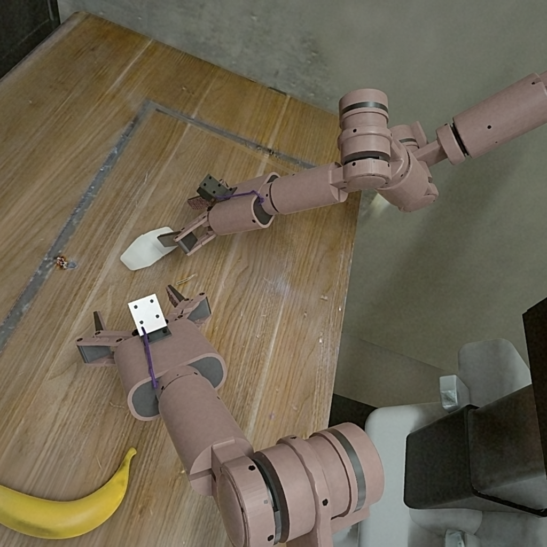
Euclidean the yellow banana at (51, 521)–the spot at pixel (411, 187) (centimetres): 58.2
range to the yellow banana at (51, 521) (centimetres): 48.8
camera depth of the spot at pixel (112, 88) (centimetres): 93.7
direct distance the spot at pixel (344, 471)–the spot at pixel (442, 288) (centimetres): 131.6
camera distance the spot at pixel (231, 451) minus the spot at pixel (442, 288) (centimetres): -120.3
